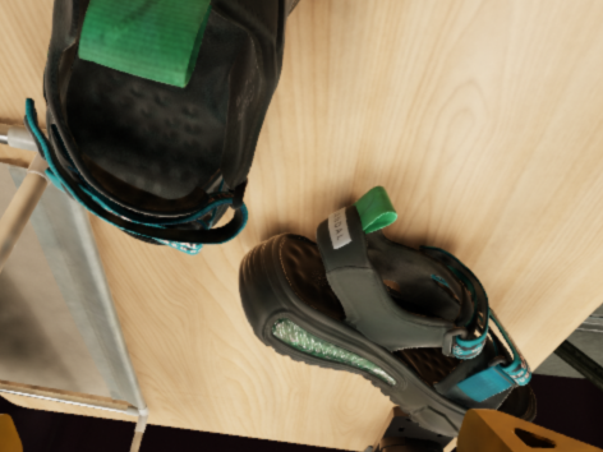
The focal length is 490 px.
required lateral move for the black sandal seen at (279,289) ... right
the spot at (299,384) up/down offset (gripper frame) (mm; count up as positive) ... -286
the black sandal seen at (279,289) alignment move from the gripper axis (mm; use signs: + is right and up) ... [13, -58]
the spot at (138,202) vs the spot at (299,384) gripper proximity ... spot at (138,202)
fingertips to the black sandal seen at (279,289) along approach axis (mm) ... 126
